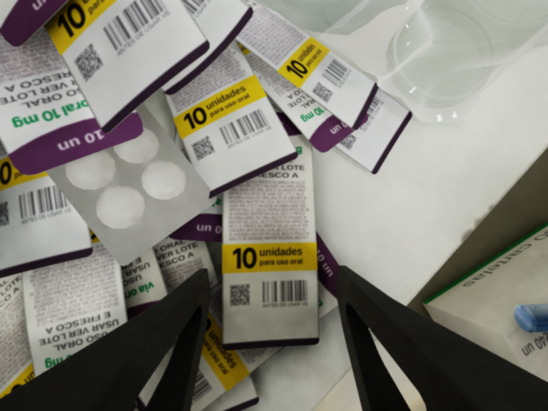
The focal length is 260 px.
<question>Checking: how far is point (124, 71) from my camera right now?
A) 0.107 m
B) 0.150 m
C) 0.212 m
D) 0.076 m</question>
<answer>D</answer>
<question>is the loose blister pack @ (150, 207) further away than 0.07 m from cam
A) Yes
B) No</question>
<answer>A</answer>
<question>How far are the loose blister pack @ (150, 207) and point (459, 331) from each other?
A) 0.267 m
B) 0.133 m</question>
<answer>A</answer>
